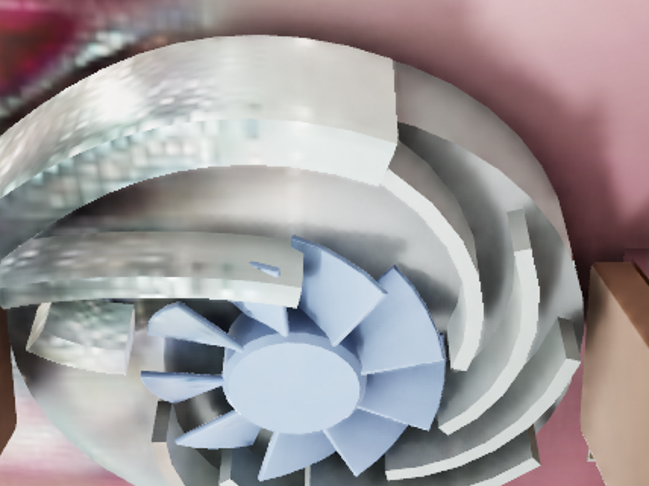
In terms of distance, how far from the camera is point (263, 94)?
73 millimetres

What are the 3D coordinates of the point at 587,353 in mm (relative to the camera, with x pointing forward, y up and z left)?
(94, -9, -22)

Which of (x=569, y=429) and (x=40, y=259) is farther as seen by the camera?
(x=569, y=429)

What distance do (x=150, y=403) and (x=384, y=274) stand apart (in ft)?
0.078

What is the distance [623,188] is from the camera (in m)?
0.090

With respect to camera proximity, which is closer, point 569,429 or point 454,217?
point 454,217

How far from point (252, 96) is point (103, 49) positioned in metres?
0.016

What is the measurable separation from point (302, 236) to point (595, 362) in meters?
0.026

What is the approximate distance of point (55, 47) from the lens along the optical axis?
8.3 cm

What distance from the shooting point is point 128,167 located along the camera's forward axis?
73 millimetres

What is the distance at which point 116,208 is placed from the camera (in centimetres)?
8.2

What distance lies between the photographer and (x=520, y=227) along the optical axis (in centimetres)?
8.0

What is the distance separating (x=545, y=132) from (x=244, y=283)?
2.6 cm

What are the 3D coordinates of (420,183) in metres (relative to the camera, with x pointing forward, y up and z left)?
(0.076, 0.004, -0.006)

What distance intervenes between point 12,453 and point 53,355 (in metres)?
0.031

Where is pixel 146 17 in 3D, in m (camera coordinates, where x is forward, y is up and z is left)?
(0.081, 0.016, 0.013)

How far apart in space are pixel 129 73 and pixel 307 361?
0.080 ft

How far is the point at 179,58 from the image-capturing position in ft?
0.255

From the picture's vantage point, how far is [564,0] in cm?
8.0

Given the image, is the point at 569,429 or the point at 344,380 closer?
the point at 344,380

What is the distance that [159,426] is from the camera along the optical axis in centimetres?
9.2
